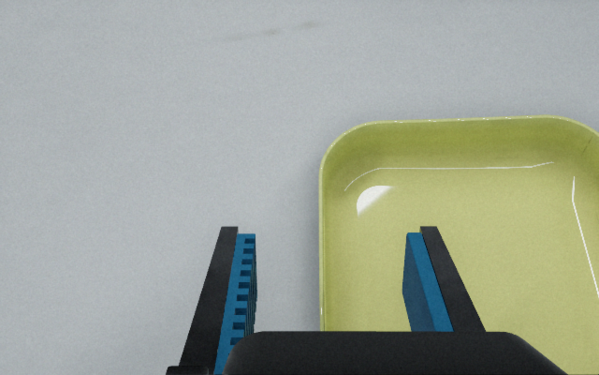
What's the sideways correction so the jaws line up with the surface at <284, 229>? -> left by 0.4 inches
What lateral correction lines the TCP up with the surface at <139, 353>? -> left by 2.0 inches
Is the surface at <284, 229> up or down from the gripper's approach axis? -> down
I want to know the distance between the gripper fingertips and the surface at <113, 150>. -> roughly 4.1 inches
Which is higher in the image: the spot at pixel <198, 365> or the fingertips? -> the fingertips
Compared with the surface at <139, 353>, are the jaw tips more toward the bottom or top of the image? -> top
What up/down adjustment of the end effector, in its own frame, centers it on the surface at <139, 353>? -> down by 1.7 inches
